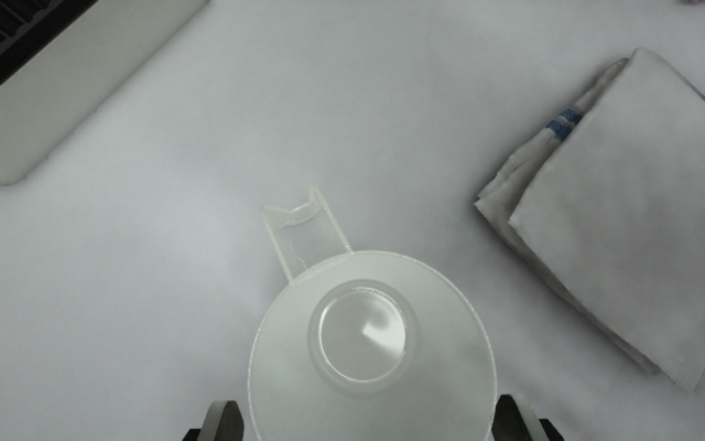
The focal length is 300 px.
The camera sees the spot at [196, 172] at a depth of 20.6 cm.
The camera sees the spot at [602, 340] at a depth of 18.4 cm.
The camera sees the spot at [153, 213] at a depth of 20.0 cm.
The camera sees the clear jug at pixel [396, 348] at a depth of 18.1 cm.
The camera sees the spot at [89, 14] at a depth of 18.0 cm.
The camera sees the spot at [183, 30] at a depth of 23.0 cm.
